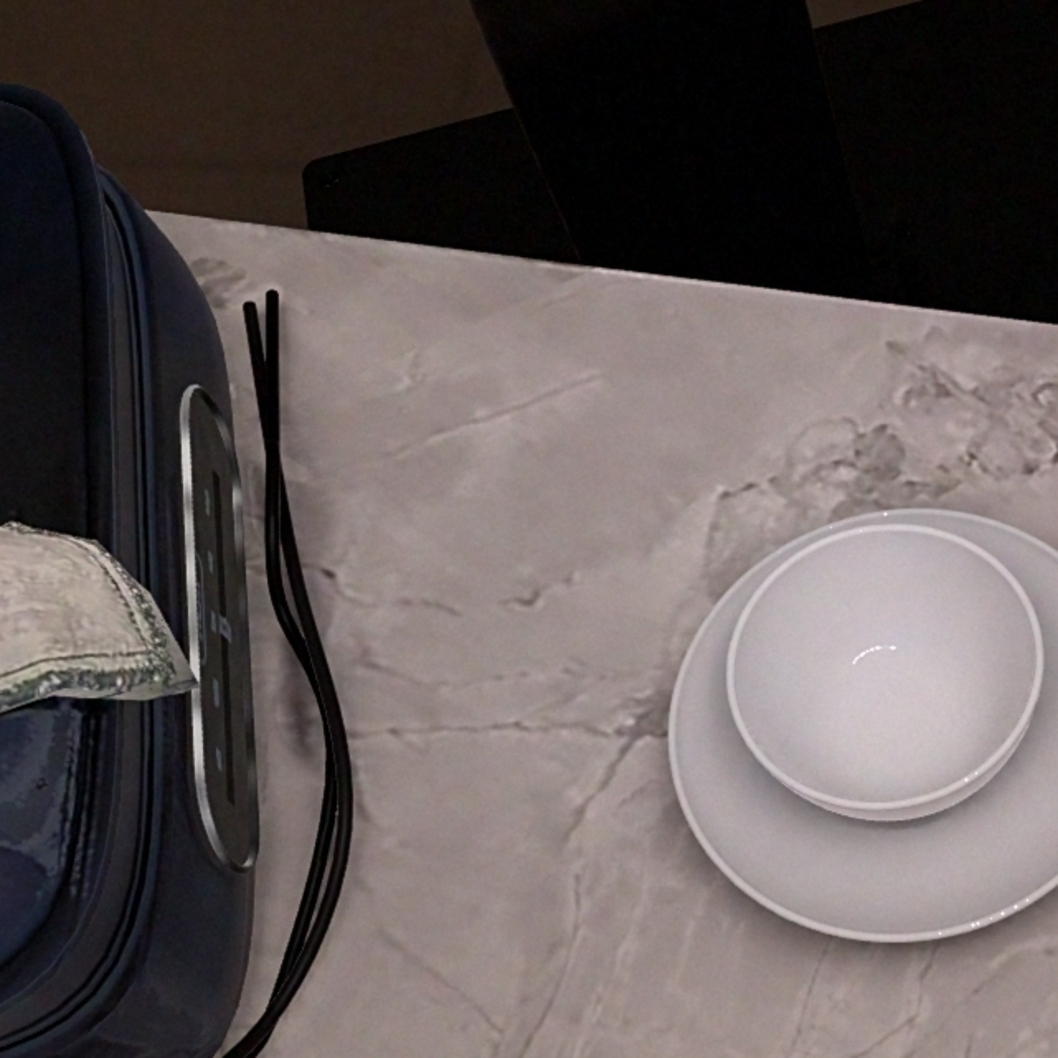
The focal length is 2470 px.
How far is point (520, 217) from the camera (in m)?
1.602
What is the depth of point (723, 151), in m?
1.154
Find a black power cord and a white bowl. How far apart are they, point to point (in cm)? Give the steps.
Black power cord: at (281, 606), depth ~ 98.0 cm
White bowl: at (883, 722), depth ~ 92.0 cm
Difference across the image ~ 24.0 cm
Depth difference = 98.0 - 92.0 = 6.0 cm
Distance = sqrt(difference across the image**2 + depth difference**2) = sqrt(24.0**2 + 6.0**2) = 24.7 cm
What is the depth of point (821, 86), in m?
1.138
